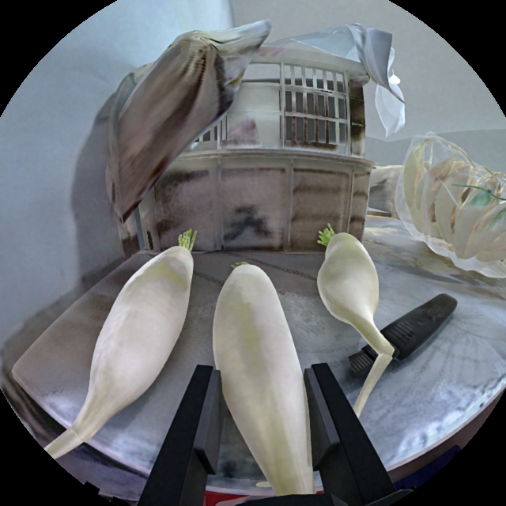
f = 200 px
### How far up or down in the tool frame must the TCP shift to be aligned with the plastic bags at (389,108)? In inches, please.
up by 9.7in

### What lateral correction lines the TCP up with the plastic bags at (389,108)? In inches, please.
right by 7.6in

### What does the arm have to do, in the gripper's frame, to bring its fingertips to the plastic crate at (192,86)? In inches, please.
left by 3.2in / up by 9.9in / forward by 5.9in

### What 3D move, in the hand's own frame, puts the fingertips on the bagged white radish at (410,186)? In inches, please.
right by 11.7in / up by 6.0in / forward by 9.2in

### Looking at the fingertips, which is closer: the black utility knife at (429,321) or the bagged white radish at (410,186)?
the black utility knife

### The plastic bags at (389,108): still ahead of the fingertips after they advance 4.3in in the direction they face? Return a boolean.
true

